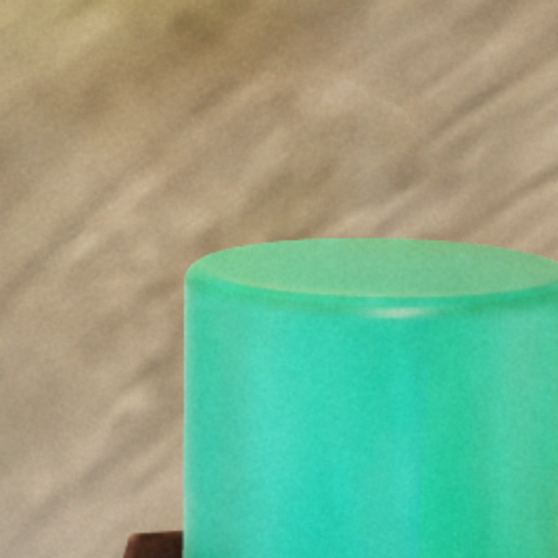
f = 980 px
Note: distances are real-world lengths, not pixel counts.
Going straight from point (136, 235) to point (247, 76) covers 0.027 m.
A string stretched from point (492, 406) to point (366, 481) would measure 0.009 m.
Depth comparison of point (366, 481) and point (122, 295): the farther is point (122, 295).
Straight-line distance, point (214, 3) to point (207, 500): 0.083 m.
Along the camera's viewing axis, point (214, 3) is 0.132 m out.
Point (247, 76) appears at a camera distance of 0.134 m.
